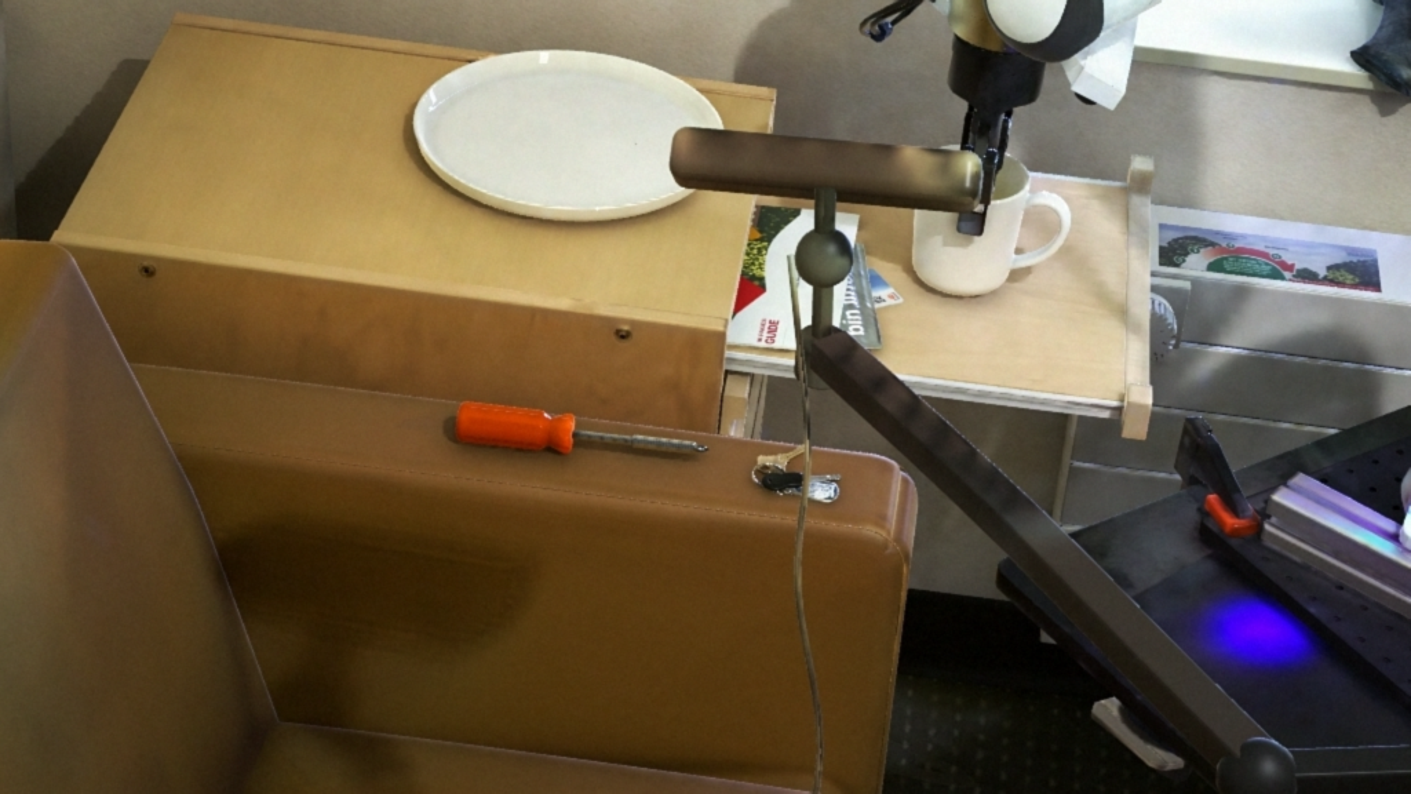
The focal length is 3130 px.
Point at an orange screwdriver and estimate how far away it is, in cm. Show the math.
Position in the image: (509, 423)
Opposite edges: (456, 420), (707, 448)
Apparent size = sqrt((707 - 456)**2 + (448 - 420)**2) = 253 px
Actual size ~ 19.0 cm
Distance = focal length * actual size / apparent size = 3130 * 19.0 / 253 = 235.1 cm
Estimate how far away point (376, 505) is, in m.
2.349
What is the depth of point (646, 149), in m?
2.656
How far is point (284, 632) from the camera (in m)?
2.432
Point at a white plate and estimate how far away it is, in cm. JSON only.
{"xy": [562, 128], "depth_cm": 267.3}
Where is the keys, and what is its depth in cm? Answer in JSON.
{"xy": [777, 472], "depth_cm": 235.3}
